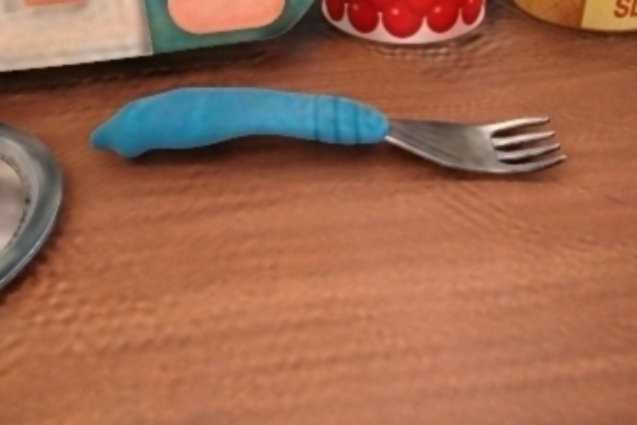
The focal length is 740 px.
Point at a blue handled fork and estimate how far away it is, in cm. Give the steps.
Position in the image: (454, 146)
Edges: (112, 118), (546, 139)
Apparent size = sqrt((546 - 112)**2 + (139 - 118)**2) = 435 px
True size ~ 12.3 cm
Depth = focal length * true size / apparent size = 740 * 12.3 / 435 = 20.9 cm
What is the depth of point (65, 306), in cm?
16.4
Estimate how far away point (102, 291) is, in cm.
16.8
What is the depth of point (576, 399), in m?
0.15
